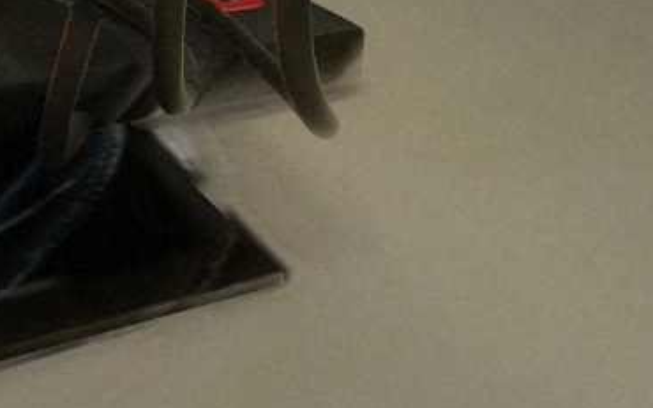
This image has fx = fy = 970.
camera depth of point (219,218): 22.8cm
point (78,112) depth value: 25.3cm
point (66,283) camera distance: 20.0cm
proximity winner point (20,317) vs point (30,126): Point (20,317)
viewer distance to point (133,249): 21.3cm
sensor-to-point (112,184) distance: 23.7cm
